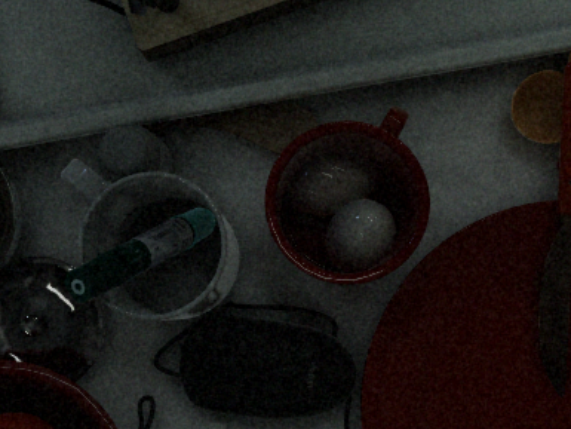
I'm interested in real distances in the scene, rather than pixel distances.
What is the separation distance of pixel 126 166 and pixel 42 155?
0.333 ft

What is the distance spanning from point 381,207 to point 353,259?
0.035 meters

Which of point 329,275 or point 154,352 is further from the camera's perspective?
point 154,352

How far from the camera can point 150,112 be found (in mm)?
590

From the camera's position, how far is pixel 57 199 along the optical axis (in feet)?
2.028

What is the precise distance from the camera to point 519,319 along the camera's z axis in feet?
1.981

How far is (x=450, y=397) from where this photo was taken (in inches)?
23.58

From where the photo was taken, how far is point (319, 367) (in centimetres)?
57.0

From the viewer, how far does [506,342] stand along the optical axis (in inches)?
23.71

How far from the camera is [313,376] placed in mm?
569

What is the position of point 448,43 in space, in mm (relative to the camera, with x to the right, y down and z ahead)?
(105, -110, 618)

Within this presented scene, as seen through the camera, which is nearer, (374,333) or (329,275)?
(329,275)

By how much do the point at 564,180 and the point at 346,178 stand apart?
0.429 feet

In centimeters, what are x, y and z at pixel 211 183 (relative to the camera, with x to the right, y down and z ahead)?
(-4.8, -2.0, 61.8)

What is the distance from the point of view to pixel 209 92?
0.592m

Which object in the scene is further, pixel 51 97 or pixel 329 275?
pixel 51 97

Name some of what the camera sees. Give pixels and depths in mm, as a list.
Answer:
- red-handled knife (555, 303): 593 mm

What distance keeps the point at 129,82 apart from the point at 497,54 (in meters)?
0.234
